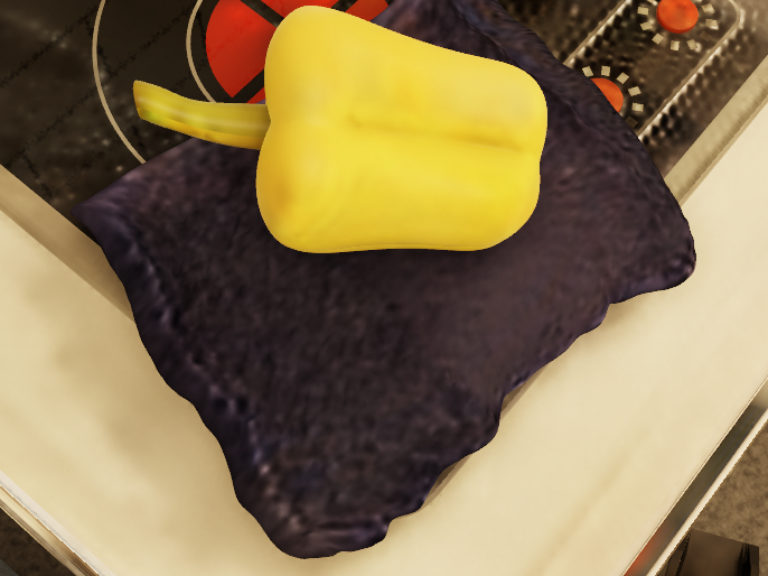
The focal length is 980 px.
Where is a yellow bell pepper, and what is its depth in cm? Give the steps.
Pixel: (403, 129)
Endpoints: (301, 250), (372, 23)
Size in the image = sqrt((372 - 301)^2 + (250 - 23)^2) = 238 px
Physical size ≈ 4.4 cm
Depth = focal length * physical size / size in the image = 980 * 4.4 / 238 = 18.1 cm
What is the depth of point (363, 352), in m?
0.215
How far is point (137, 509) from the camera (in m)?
0.220
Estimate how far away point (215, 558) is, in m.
0.218
